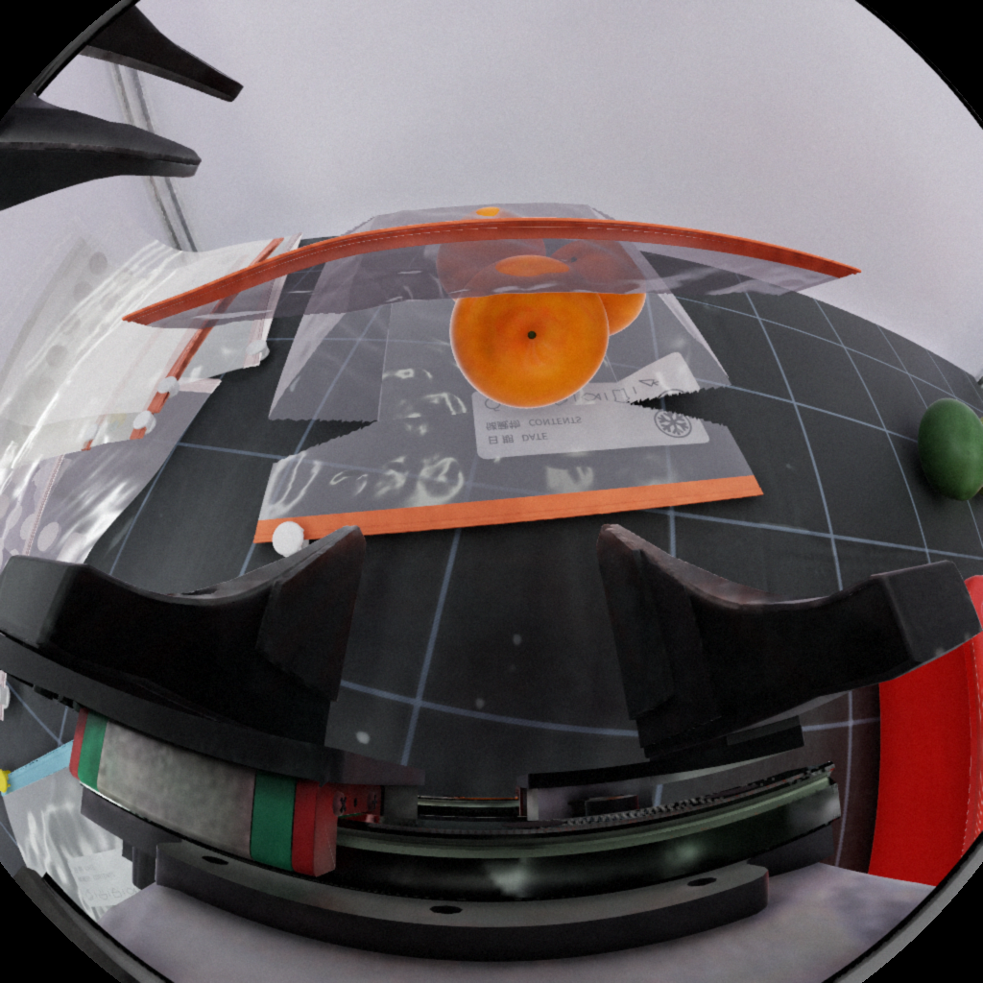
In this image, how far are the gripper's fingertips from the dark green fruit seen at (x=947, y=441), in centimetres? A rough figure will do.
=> 34
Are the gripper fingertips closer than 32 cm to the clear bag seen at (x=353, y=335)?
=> yes
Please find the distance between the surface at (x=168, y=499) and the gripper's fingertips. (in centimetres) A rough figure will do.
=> 21
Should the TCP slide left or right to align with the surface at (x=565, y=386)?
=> right
